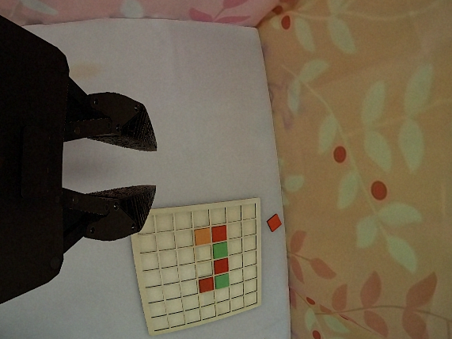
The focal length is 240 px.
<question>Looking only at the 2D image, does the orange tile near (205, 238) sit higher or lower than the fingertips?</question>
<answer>lower</answer>
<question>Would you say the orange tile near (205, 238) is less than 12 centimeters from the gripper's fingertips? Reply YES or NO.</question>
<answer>NO</answer>
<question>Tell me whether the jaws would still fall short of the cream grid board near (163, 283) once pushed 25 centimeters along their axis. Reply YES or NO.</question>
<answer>NO</answer>
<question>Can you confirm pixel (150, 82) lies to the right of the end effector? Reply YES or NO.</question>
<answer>NO</answer>
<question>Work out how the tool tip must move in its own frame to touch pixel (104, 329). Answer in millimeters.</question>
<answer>left 149 millimeters, down 256 millimeters, forward 78 millimeters</answer>
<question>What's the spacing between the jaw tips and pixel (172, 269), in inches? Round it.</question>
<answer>roughly 9 inches</answer>
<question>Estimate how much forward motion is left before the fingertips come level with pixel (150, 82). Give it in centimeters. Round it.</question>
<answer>roughly 12 centimeters</answer>
